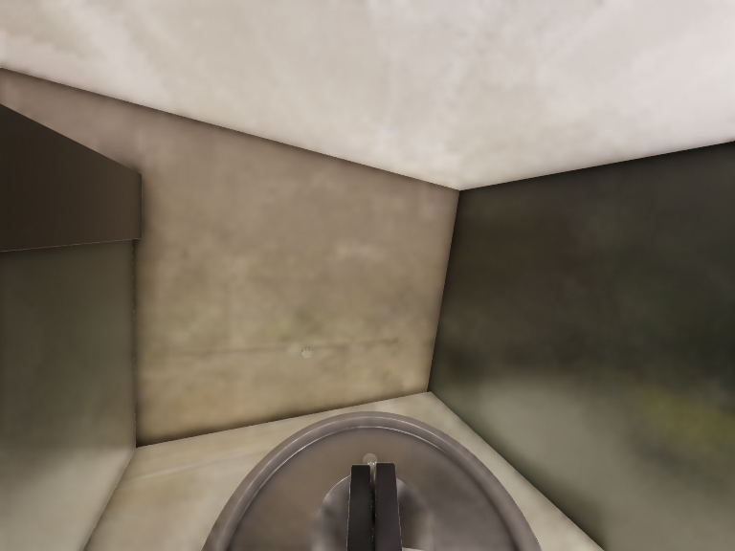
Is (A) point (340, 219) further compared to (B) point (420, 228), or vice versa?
(B) point (420, 228)

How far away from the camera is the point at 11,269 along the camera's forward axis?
8.6cm

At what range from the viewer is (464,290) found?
0.921 feet

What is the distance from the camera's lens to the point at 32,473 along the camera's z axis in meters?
0.10

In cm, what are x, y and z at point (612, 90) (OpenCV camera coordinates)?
(10.0, -7.6, 10.3)

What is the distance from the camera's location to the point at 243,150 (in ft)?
0.65

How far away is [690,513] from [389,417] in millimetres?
166

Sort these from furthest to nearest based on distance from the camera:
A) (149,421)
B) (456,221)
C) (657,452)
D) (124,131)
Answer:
(456,221), (149,421), (124,131), (657,452)

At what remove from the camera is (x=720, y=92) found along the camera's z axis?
3.83 inches

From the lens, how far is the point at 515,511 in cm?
9.9

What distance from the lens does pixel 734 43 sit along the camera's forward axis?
0.253 feet

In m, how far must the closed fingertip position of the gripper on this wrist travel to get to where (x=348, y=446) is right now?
0.04

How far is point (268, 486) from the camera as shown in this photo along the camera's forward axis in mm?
113

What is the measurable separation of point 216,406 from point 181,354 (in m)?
0.06

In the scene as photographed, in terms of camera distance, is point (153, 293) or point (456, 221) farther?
point (456, 221)

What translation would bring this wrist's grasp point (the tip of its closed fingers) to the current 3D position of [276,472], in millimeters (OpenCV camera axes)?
(-46, 12, 23)

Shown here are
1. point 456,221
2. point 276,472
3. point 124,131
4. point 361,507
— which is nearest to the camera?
point 361,507

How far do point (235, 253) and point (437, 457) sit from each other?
199 mm

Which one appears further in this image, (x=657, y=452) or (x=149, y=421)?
(x=149, y=421)

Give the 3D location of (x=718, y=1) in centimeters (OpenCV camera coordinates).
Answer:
(9.2, -7.2, 6.6)

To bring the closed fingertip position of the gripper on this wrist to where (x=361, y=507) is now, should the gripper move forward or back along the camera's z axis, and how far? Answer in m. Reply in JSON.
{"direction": "back", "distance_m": 0.018}

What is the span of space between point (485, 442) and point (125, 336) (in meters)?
0.32

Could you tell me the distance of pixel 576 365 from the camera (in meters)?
0.18

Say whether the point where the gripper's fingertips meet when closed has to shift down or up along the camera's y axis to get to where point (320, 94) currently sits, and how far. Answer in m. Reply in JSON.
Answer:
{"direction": "up", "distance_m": 0.176}

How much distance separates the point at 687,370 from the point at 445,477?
14.6 cm

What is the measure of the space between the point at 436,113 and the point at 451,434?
27.6 centimetres

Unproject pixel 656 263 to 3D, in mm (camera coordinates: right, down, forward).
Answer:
(172, -7, 150)
